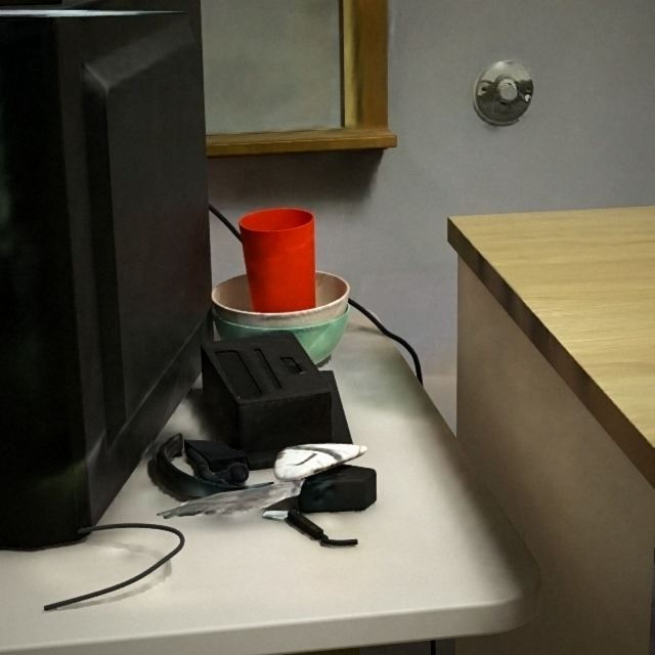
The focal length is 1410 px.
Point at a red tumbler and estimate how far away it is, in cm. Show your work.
Location: (279, 241)
Opposite edges: (244, 262), (315, 259)
Apparent span = sqrt((315 - 244)^2 + (262 - 259)^2) = 71 px
Actual span ≈ 7.5 cm
Depth = focal length * actual span / apparent span = 1410 * 7.5 / 71 = 148.9 cm
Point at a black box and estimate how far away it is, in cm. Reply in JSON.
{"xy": [279, 374], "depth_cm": 134.2}
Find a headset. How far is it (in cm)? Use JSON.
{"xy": [166, 473], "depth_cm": 123.2}
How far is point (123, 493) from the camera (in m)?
1.23
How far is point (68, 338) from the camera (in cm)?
108.7
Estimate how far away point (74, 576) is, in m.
1.09
